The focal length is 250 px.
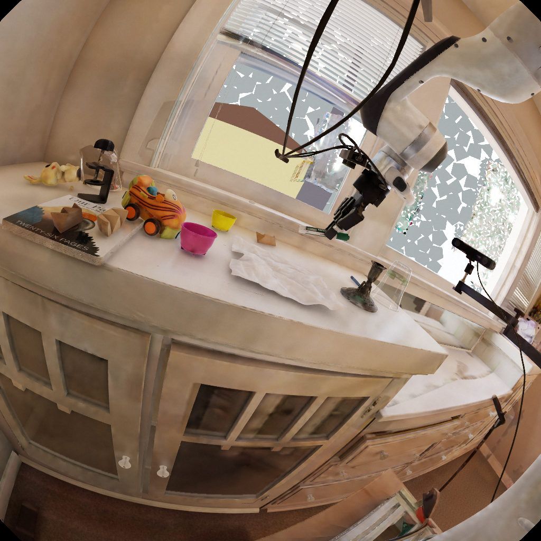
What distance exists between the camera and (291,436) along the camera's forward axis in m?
0.486

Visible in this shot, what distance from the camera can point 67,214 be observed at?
234 millimetres

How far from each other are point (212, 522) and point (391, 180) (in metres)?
1.351

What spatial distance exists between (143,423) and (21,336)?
0.298 m

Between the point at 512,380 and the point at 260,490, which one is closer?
the point at 260,490

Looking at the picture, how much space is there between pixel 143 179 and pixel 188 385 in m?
0.343

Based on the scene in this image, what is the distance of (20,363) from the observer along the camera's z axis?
0.310m

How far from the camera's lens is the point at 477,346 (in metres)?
1.310

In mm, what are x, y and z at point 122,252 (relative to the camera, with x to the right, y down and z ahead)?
(-190, -23, 288)

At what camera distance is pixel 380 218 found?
0.785m

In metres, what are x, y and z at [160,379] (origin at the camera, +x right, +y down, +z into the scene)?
(-0.276, 0.273, 0.554)

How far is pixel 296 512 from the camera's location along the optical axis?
82.2 cm

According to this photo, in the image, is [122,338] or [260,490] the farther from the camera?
[260,490]

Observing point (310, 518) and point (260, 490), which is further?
point (260, 490)

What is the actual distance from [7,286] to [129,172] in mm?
437

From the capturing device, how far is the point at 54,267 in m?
0.233

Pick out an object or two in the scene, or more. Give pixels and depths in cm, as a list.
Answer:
- white paper towel [253, 263]: 40.7 cm
- dark metal candlestick [358, 299]: 49.3 cm
- clear container [391, 283]: 57.3 cm

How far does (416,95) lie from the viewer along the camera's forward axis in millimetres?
619
